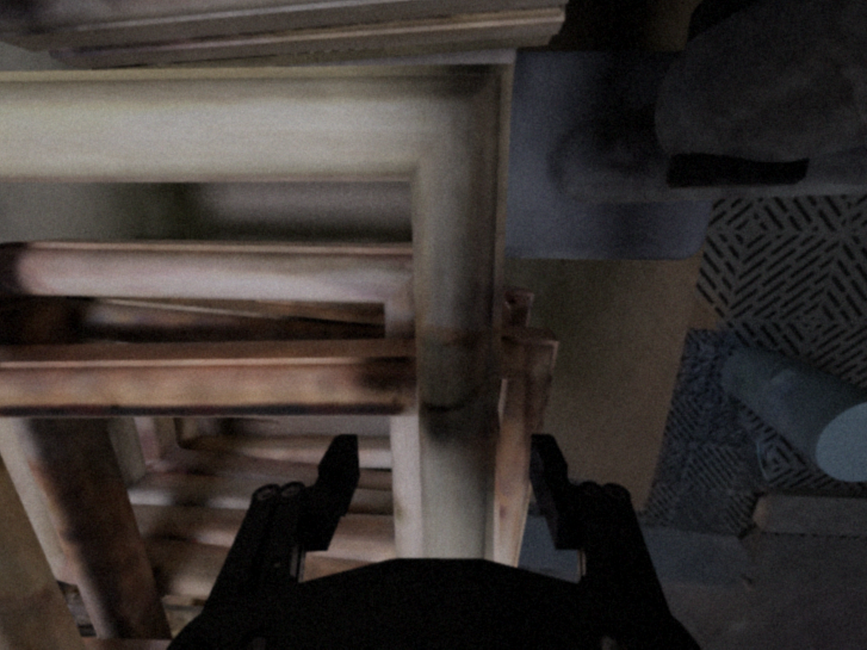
Input: What's the horizontal offset of pixel (658,104) from the tool tip in this view (mm)?
Output: 197 right
Input: What's the horizontal offset of pixel (37,364) from the tool tip in this view (mm)?
Output: 236 left
Input: Looking at this photo, what's the depth of pixel (37,364) (mm)? Leave out the unit.
Output: 200
Input: Pixel (658,104) — depth (mm)? Leave out the unit.
Output: 327
Input: Seen from my wrist camera, is pixel (658,104) above or below my line, and how far (mm)?
Output: 197 up
